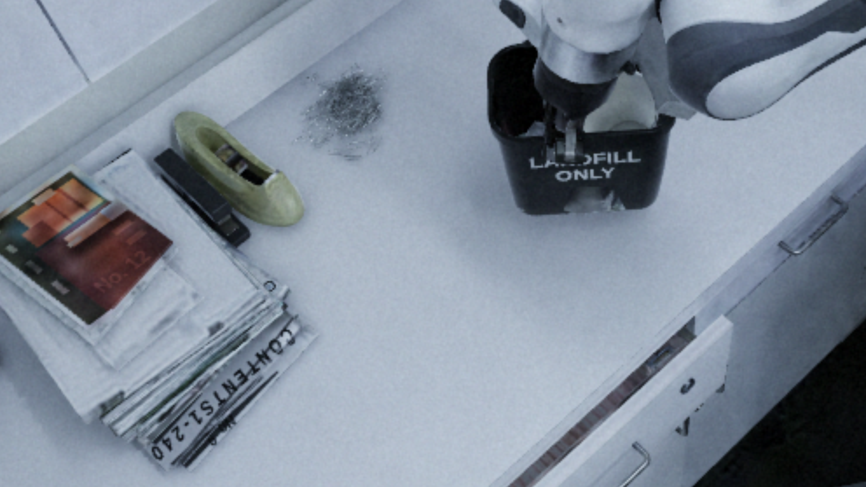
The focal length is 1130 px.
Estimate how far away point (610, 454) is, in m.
1.26
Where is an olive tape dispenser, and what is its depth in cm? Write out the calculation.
Pixel: (273, 198)
Edge pixels: (174, 127), (299, 221)
Apparent size = sqrt((299 - 174)^2 + (221 - 127)^2) = 156 px
True size: about 19.2 cm
Distance from the camera = focal length * true size / apparent size = 1130 * 19.2 / 156 = 139.1 cm
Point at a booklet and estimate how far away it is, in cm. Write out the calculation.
Pixel: (58, 219)
Edge pixels: (32, 287), (109, 192)
Apparent size = sqrt((109 - 32)^2 + (287 - 192)^2) = 122 px
True size: about 13.6 cm
Distance from the camera = focal length * true size / apparent size = 1130 * 13.6 / 122 = 126.0 cm
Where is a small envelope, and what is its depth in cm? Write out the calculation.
Pixel: (177, 299)
Edge pixels: (100, 355), (185, 281)
Apparent size = sqrt((185 - 100)^2 + (355 - 281)^2) = 113 px
True size: about 11.5 cm
Distance from the camera = focal length * true size / apparent size = 1130 * 11.5 / 113 = 115.0 cm
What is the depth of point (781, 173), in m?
1.33
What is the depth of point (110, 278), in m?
1.21
